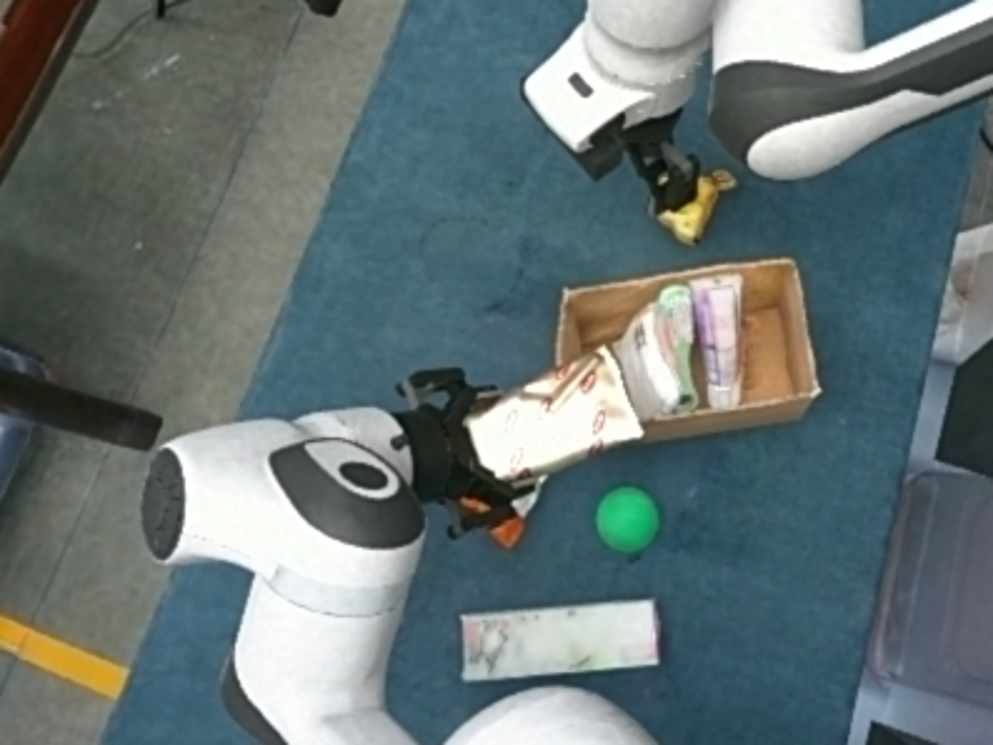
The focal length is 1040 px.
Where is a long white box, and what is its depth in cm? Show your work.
Position in the image: (629, 628)
Endpoints: (463, 647), (657, 632)
Size in pixels = sqrt((657 - 463)^2 + (647 - 632)^2) = 195 px
Physical size ≈ 19.1 cm
Depth = focal length * physical size / size in pixels = 1040 * 19.1 / 195 = 101.9 cm
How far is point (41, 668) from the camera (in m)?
1.802
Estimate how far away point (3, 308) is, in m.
2.025
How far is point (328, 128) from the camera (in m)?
2.111
